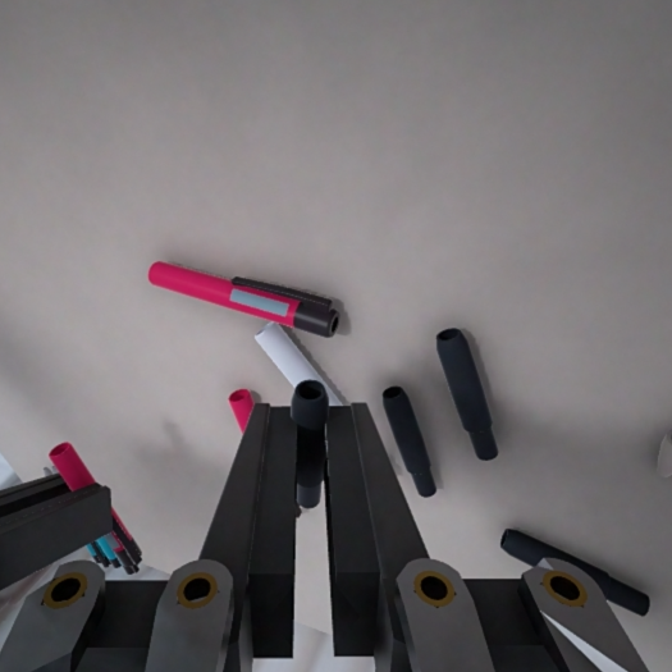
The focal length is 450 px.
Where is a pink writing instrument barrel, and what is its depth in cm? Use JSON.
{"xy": [305, 312], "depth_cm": 16.2}
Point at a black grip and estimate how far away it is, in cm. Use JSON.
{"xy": [398, 401], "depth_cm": 16.5}
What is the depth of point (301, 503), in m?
0.145
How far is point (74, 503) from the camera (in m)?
0.205
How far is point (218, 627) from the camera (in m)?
0.063
